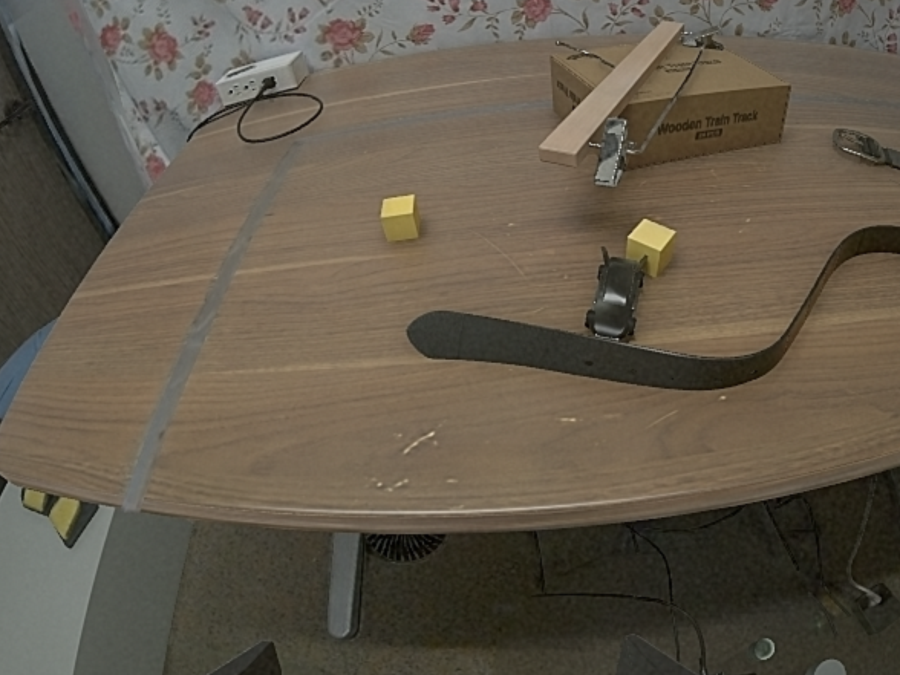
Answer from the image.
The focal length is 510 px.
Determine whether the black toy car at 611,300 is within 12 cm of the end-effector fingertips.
No
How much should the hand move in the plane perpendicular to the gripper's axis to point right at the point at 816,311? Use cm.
Right by 24.8 cm, up by 6.2 cm
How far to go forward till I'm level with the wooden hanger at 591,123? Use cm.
25.9 cm
